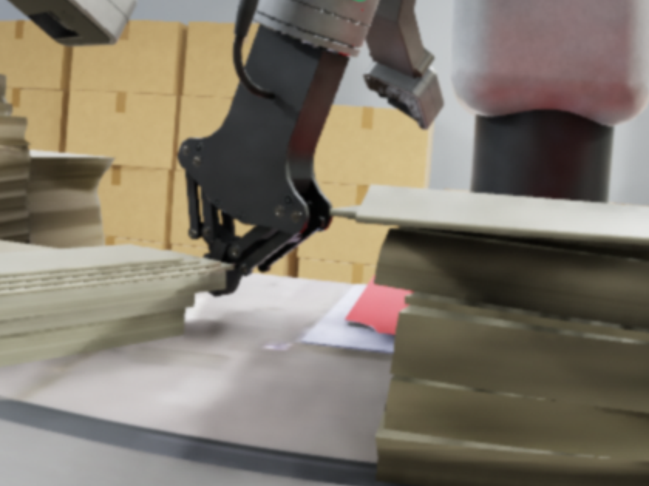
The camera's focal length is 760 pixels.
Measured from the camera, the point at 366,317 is 0.403 m away.
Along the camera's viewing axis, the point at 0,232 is 0.697 m out.
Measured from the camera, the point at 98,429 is 0.227 m away.
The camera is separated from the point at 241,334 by 0.365 m.
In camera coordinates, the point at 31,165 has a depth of 0.766 m.
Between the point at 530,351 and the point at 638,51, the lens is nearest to the point at 530,351.
